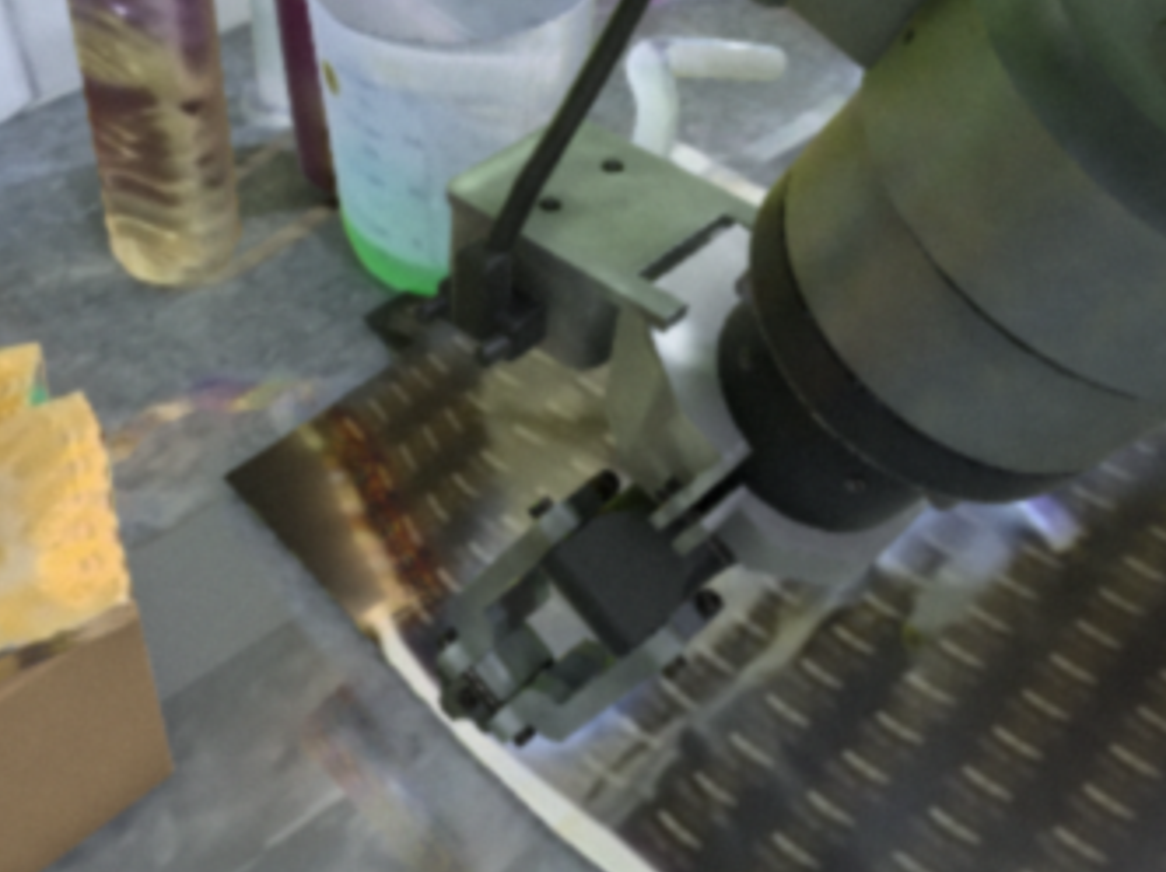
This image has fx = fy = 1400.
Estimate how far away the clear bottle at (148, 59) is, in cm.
58.6
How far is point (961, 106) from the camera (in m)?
0.181
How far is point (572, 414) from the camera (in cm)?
57.0
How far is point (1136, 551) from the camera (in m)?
0.504
